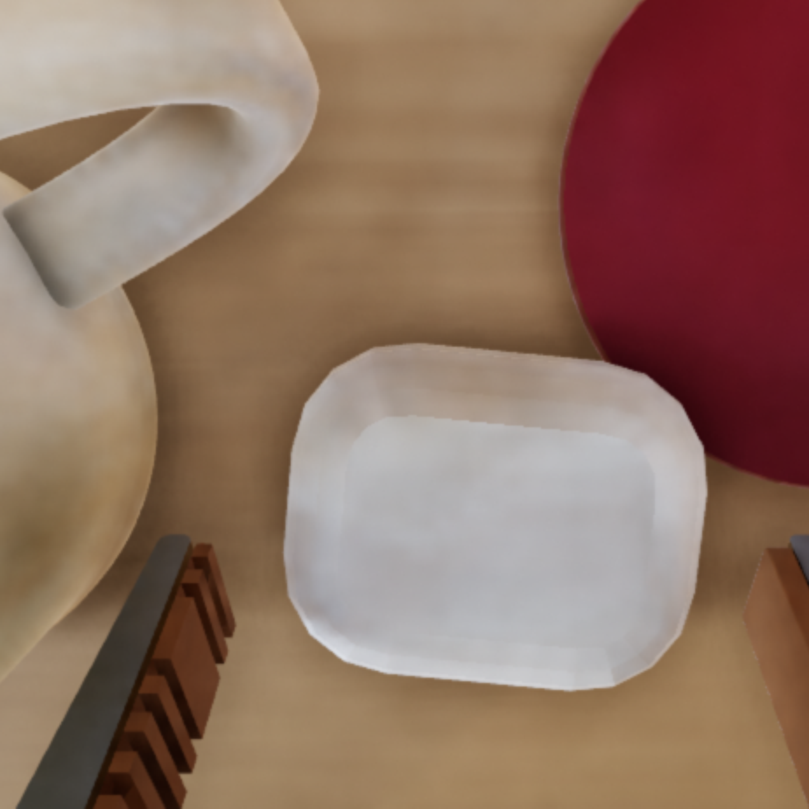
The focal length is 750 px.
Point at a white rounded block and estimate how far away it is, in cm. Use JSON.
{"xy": [571, 548], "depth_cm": 9.6}
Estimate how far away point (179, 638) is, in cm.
8.2
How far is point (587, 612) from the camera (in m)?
0.097
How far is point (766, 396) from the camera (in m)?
0.111
